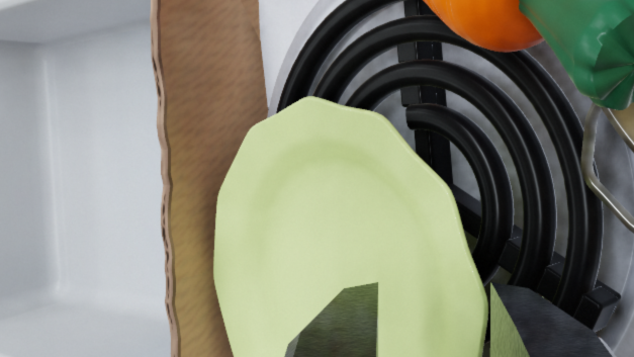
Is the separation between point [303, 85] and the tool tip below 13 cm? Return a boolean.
true

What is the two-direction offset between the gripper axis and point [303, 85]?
left by 3.2 cm; up by 4.8 cm

